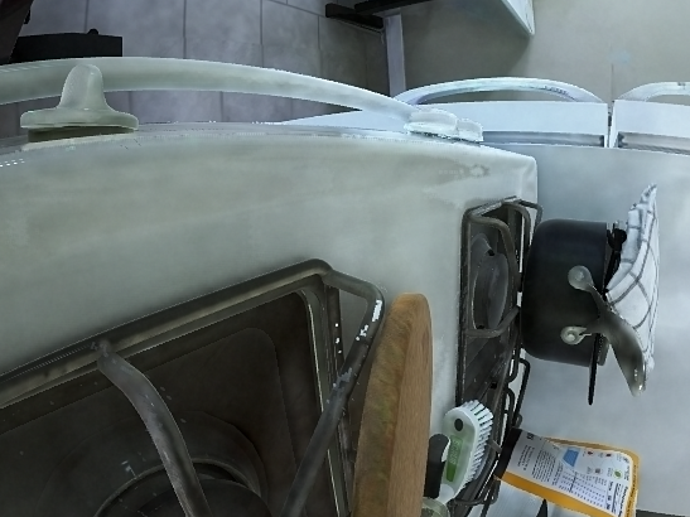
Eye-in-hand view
Input: What distance is there between the point at (188, 468) and the oven door handle @ (157, 77) (centimeters)? Tell me briefly.
Output: 23.5 centimeters or so.
Input: From the camera, how far is the black pan @ (564, 313) (centimeters)? Tell me briefly.
Output: 33.3 centimeters.
Input: Compute the depth of the oven door handle @ (157, 77) in camera coordinates. Give it in centimeters. Tell me briefly.
Output: Looks like 22.4 centimeters.
Input: At what distance from the camera does the burner knob @ (420, 120) appear (centimeters)? Tell me briefly.
Output: Approximately 40.1 centimeters.
Input: What's the camera depth reading for the grate @ (71, 358) (centimeters)? Answer in a sentence.
Output: The depth is 8.7 centimeters.
Input: how far away is the point at (445, 376) from the camera in this shot
Give it in centimeters. Tell me briefly.
Output: 32.9 centimeters from the camera.
